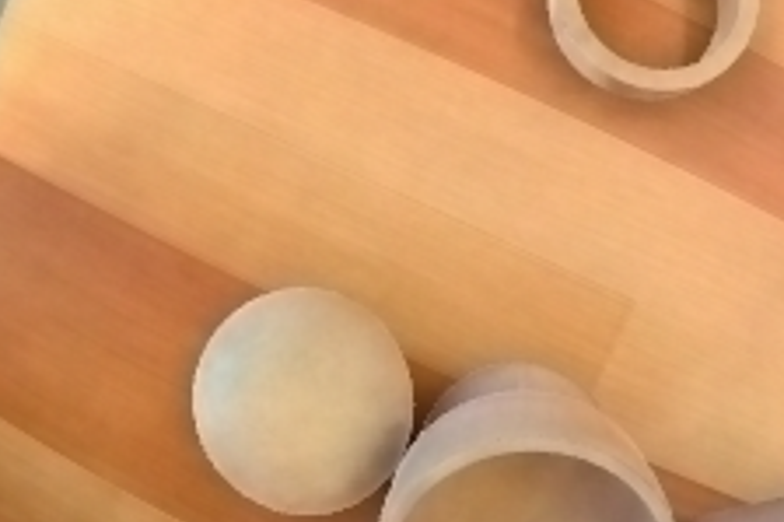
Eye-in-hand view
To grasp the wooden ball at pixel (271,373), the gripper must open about 3.9 centimetres.
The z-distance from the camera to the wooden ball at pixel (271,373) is 12.2 centimetres.
